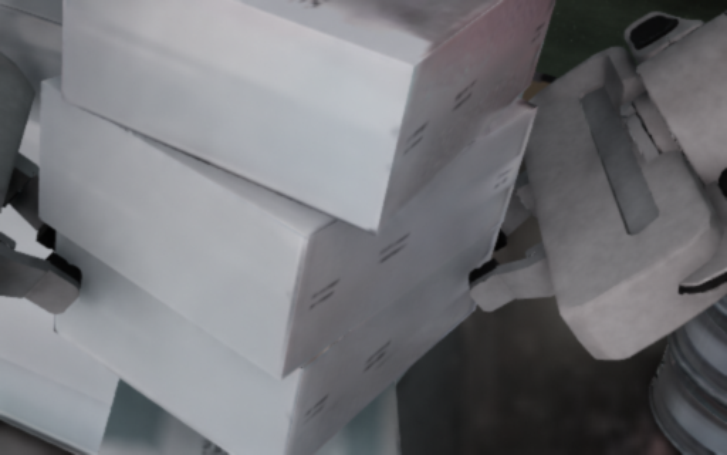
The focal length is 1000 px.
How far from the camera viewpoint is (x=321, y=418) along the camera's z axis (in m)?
0.421

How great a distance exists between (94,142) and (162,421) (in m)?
0.144

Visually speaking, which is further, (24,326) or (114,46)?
(24,326)

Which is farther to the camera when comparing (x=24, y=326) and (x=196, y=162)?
(x=24, y=326)

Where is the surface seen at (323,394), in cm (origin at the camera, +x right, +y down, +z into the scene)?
(-1.7, 6.8, 41.0)

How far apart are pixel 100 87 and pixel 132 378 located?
0.462 ft

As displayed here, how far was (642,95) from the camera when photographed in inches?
18.68

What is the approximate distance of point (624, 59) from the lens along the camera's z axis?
519 millimetres

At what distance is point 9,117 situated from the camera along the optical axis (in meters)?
0.456

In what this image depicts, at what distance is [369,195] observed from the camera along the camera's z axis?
1.098 feet

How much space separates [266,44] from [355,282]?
10.3 centimetres

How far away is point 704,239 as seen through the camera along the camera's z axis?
400 mm

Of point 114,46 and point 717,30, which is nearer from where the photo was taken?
point 114,46

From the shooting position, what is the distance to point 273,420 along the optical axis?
40.0 centimetres

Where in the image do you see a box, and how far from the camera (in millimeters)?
[280, 279], 349 millimeters

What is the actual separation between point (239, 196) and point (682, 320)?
193 millimetres

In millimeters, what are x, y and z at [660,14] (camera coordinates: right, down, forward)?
(155, -110, 519)

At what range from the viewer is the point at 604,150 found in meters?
0.491
